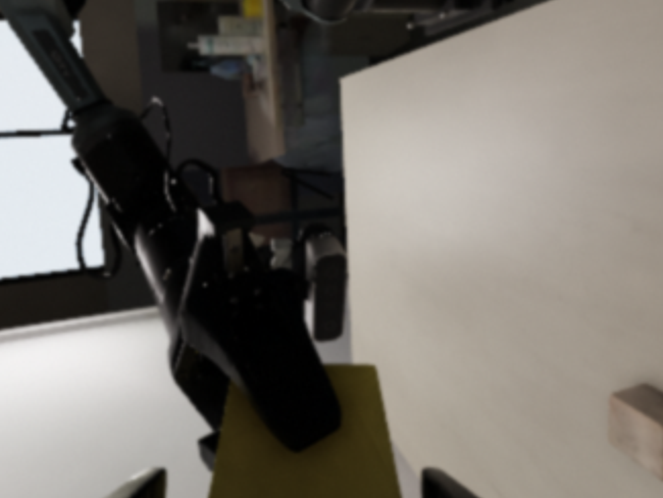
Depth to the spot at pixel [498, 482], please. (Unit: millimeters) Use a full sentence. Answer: Looking through the camera, the spot at pixel [498, 482] is about 584 millimetres away.
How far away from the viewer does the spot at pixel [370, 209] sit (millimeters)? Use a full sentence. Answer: The camera's distance to the spot at pixel [370, 209] comes out to 805 millimetres.
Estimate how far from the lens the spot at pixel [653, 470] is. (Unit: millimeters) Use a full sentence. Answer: The photo places the spot at pixel [653, 470] at a depth of 340 millimetres.
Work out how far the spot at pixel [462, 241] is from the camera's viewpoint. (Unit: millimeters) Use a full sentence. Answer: The distance from the camera to the spot at pixel [462, 241] is 556 millimetres.
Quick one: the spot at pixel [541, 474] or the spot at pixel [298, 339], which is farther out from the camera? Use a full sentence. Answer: Between the spot at pixel [541, 474] and the spot at pixel [298, 339], the one that lies farther from the camera is the spot at pixel [541, 474].
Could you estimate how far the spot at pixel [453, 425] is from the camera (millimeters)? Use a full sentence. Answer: The spot at pixel [453, 425] lies at roughly 659 millimetres from the camera.
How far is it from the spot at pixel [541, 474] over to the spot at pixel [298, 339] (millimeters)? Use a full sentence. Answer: As the crow flies, the spot at pixel [541, 474] to the spot at pixel [298, 339] is 438 millimetres.
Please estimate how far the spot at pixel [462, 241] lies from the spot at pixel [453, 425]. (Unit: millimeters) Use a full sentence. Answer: The actual distance between the spot at pixel [462, 241] and the spot at pixel [453, 425] is close to 271 millimetres.
